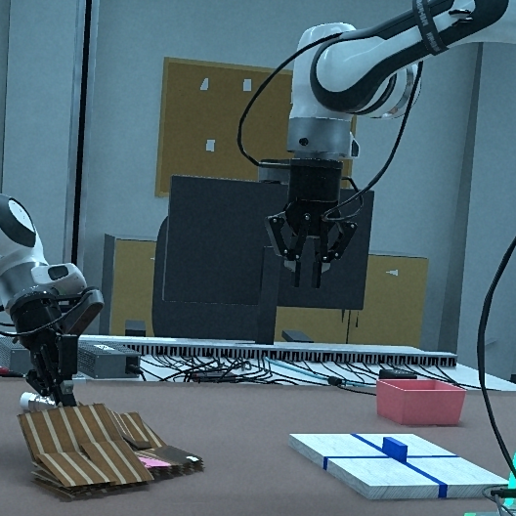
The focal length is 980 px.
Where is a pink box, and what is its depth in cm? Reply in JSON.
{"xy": [412, 410], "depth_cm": 189.8}
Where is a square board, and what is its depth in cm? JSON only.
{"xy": [451, 477], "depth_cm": 146.5}
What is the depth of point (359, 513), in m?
1.324
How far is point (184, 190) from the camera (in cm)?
269.0
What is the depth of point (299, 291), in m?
2.809
